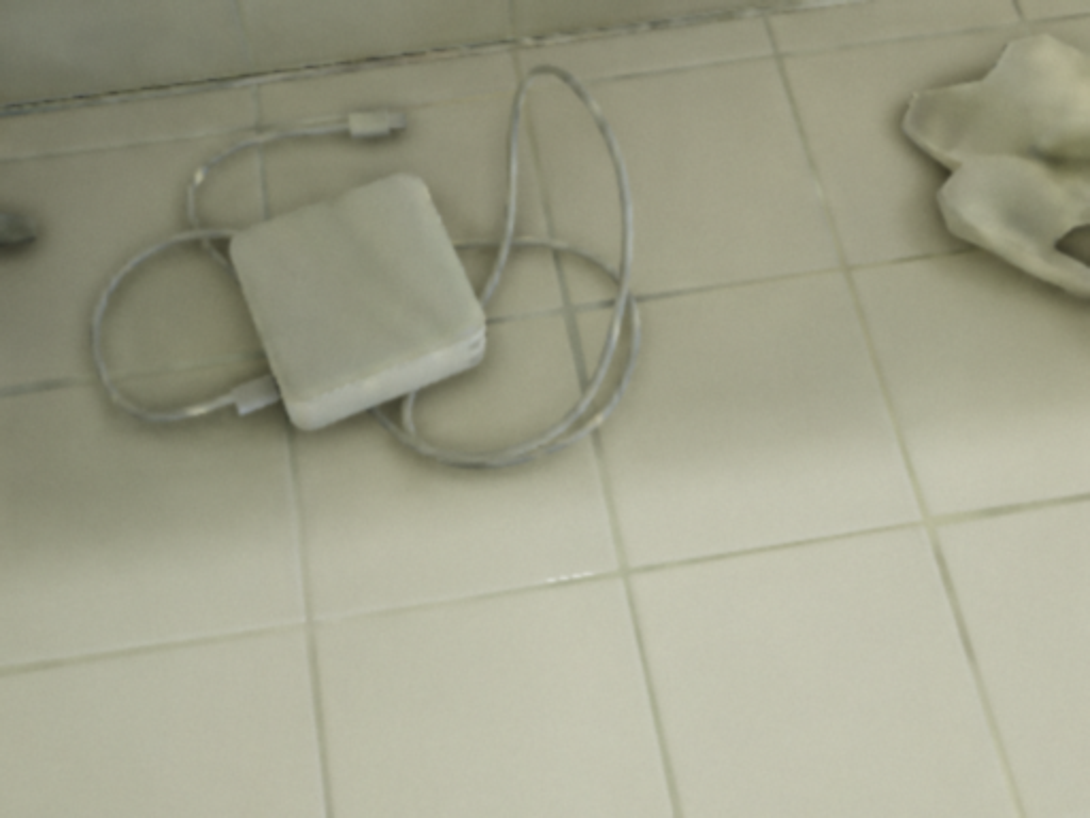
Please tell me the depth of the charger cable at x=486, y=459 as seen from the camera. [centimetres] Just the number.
50.9
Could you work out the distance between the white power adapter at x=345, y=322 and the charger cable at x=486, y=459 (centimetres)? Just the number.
7.1
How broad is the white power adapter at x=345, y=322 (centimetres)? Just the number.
7.7
